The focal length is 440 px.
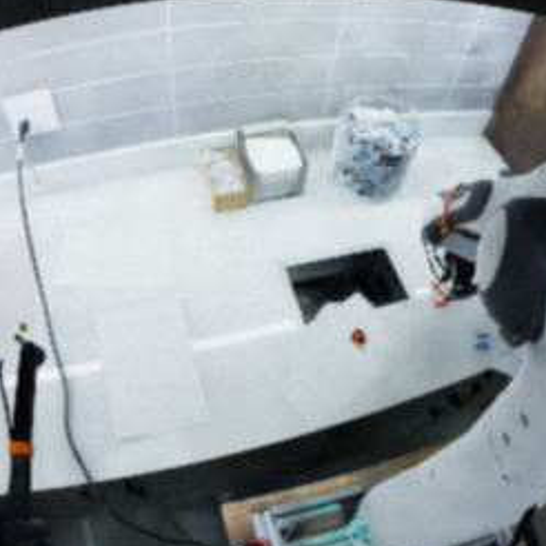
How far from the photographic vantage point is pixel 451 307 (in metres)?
0.964

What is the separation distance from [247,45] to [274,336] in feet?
2.133

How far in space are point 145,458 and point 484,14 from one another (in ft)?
4.368

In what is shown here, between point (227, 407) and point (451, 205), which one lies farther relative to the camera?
point (227, 407)

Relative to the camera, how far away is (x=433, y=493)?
1.320ft

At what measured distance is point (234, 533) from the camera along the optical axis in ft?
2.518

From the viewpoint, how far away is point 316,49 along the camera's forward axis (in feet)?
3.176

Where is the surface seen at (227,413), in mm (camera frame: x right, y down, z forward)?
(-89, 267, 809)

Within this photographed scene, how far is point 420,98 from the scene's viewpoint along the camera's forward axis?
3.867 ft

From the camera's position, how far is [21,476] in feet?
1.365

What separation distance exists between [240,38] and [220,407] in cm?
78.4

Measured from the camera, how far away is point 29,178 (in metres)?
1.023

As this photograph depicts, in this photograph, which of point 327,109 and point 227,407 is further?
point 327,109

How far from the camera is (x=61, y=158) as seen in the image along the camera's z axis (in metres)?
1.025

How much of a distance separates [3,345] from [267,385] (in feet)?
1.929

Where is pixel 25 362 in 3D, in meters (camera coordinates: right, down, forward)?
(-0.316, 0.115, 0.497)

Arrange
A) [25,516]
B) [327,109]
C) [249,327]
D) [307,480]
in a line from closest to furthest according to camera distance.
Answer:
[25,516], [249,327], [327,109], [307,480]
